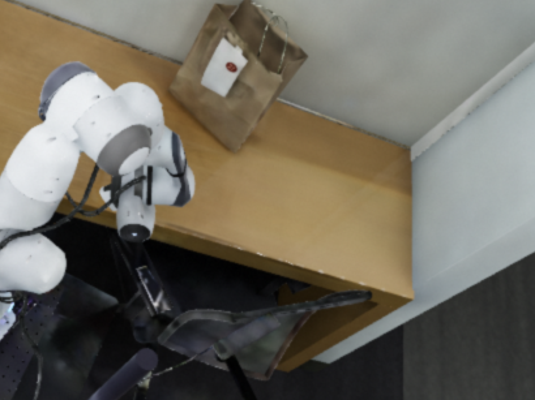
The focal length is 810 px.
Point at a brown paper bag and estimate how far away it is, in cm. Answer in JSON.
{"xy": [255, 67], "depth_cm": 204.1}
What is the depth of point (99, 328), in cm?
198.9
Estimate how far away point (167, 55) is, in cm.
229.1
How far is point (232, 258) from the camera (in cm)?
222.9
